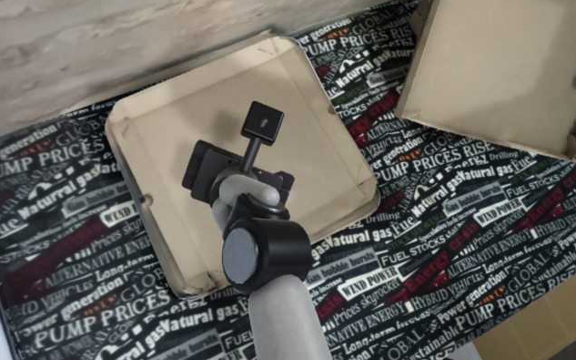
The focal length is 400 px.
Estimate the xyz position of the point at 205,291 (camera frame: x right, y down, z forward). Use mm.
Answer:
(-146, 197, 724)

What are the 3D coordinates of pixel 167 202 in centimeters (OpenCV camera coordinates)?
(-22.6, 4.3, 77.0)

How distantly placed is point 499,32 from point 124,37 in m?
0.641

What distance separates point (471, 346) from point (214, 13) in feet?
4.485

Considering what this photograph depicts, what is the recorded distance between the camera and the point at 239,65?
852 mm

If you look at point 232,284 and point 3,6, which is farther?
point 3,6

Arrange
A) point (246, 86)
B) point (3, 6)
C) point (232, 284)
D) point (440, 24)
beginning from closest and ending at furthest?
1. point (232, 284)
2. point (3, 6)
3. point (440, 24)
4. point (246, 86)

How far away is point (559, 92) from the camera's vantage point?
666 millimetres

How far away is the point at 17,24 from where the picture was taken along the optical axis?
595 millimetres

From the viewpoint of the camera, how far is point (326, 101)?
0.847 metres

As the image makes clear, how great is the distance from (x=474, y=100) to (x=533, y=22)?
15.0cm

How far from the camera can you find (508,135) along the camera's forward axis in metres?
0.698

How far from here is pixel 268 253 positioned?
1.061ft

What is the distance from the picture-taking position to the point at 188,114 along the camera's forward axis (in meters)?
0.820

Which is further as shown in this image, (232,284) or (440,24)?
(440,24)

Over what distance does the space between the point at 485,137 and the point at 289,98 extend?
392 mm

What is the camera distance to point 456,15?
2.081 ft
